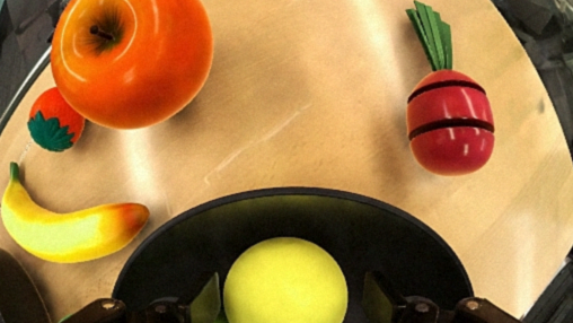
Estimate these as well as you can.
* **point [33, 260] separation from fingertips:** 24.6 centimetres
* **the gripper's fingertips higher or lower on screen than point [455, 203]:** lower
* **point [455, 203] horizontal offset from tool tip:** 11.0 centimetres to the right
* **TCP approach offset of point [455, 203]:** 2.3 centimetres
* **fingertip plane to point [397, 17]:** 2.7 centimetres
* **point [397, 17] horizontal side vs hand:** right
